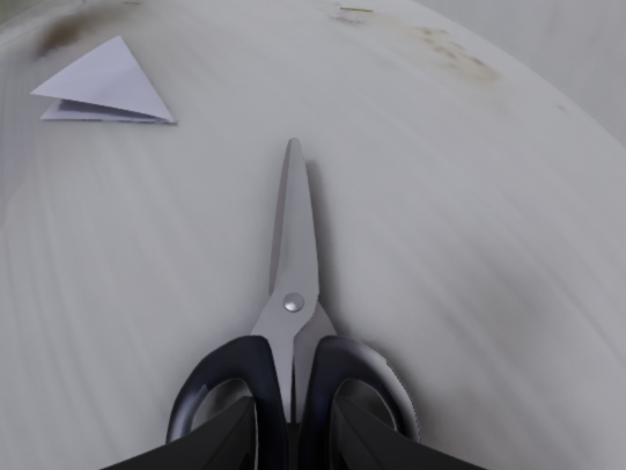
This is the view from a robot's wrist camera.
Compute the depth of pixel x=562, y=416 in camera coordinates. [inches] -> Its depth is about 3.6 in.
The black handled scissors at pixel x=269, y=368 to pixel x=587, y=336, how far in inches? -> Roughly 4.8 in.
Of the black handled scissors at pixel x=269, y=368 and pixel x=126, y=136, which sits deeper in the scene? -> Pixel x=126, y=136, I'd say.
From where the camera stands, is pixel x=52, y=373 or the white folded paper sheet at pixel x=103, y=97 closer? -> It's pixel x=52, y=373.
